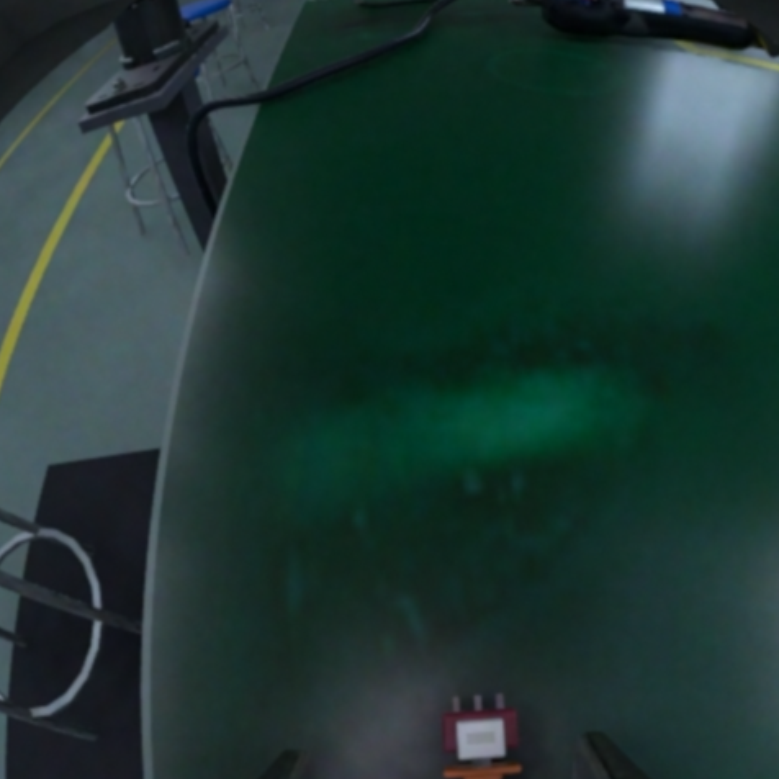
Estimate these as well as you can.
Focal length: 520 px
Which of the black electric screwdriver at [575, 13] and the surface at [503, 202] is closer to the fingertips of the robot arm?
Answer:
the surface at [503, 202]
How far left or right of the fingertips is the surface at [617, 637]? I need it in cm. Spell it out.
Answer:
four centimetres to the right
In the wrist cam, what up/down offset separates the end effector's pointing axis from the surface at [617, 637]? I need it in cm. Spell it out.
Answer:
one centimetre up
